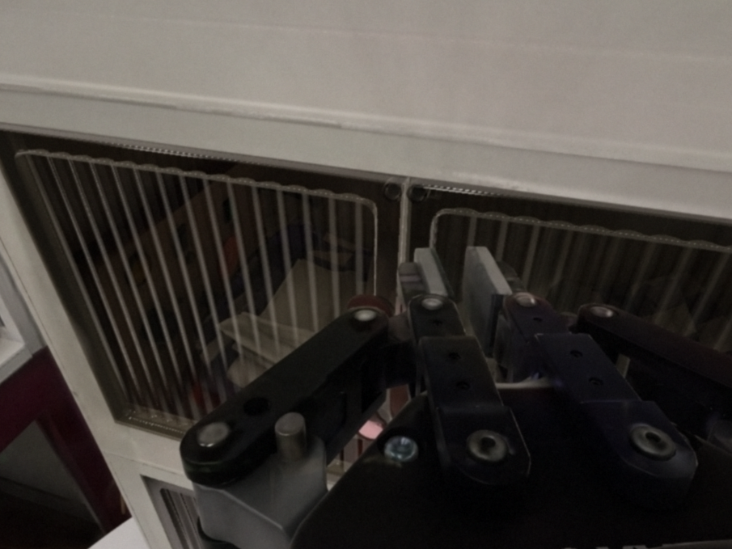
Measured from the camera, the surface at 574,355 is 9.9 cm away.
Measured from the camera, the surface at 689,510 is 7.2 cm away.
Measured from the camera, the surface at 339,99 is 16.8 cm away.
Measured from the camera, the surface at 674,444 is 7.3 cm away.
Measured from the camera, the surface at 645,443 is 7.2 cm away.
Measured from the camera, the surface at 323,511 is 7.2 cm away.
